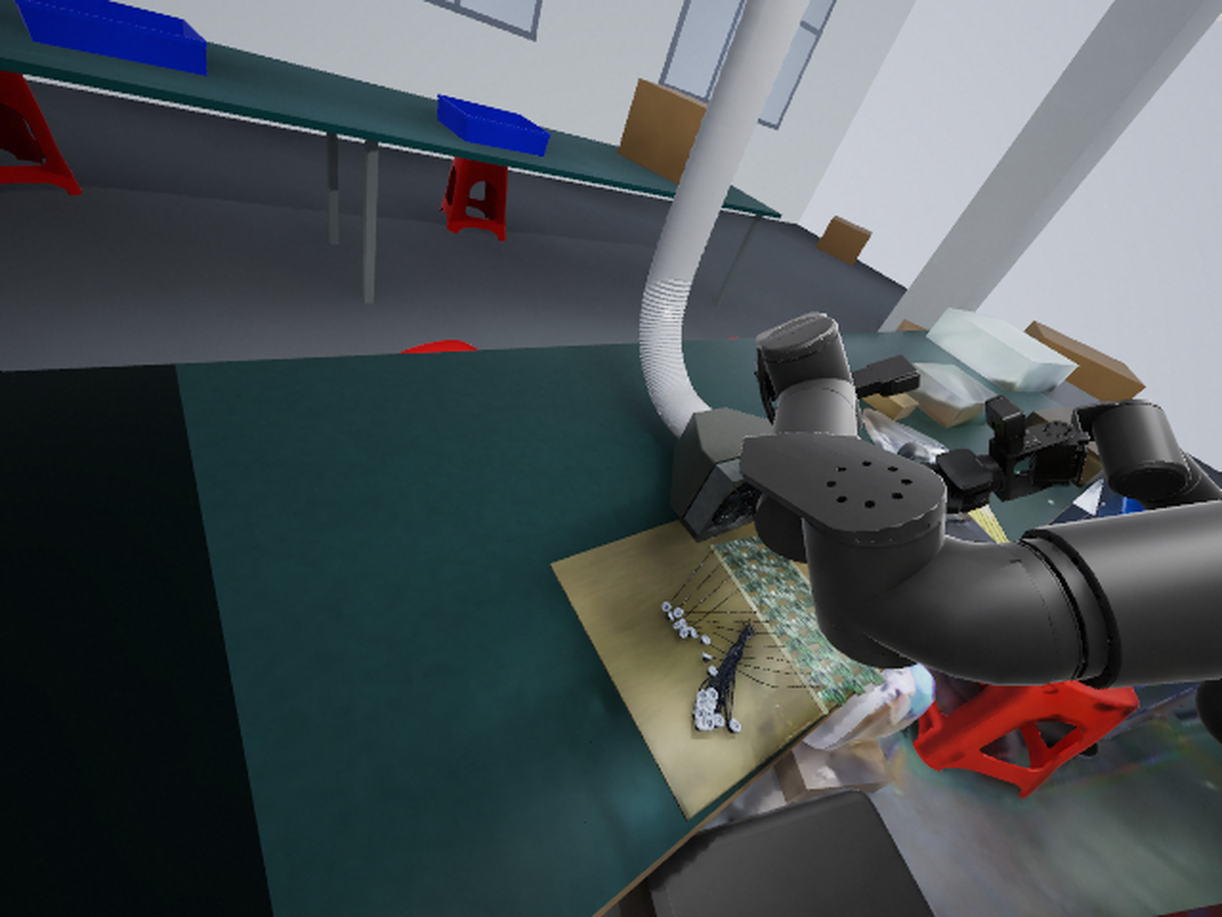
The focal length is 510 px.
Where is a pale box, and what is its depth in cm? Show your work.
Position in the image: (999, 344)
Endpoints: (940, 317), (1057, 387)
Size in pixels = sqrt((1057 - 940)^2 + (387 - 317)^2) = 136 px
Real size ≈ 58.3 cm
Depth = focal length * real size / size in pixels = 510 * 58.3 / 136 = 218.6 cm
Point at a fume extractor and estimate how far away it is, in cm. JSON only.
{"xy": [707, 486], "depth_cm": 79.1}
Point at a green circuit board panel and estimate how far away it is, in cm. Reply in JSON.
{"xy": [785, 593], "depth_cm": 78.8}
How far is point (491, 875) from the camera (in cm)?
43.4
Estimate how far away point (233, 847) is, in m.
0.398
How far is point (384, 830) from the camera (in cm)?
43.4
